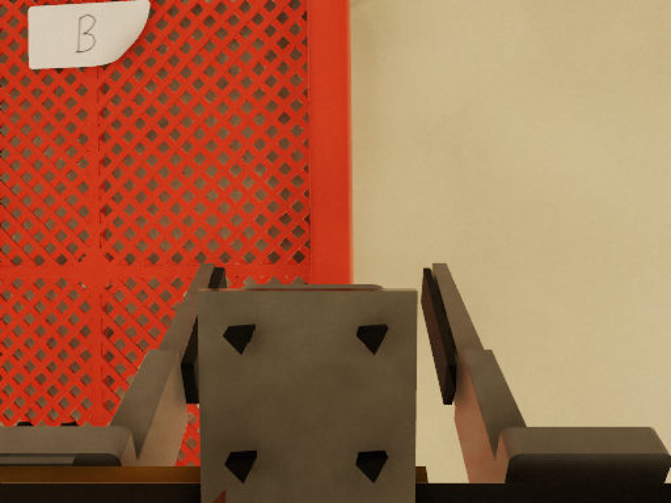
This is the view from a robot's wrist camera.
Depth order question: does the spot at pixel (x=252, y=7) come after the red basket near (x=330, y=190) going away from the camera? Yes
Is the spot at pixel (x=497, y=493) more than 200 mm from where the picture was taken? No
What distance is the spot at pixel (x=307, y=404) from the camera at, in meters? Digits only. 0.075
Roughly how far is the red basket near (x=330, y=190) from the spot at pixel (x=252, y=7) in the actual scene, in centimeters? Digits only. 14.0
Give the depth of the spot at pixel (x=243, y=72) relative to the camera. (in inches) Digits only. 11.5
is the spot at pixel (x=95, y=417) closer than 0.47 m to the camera Yes
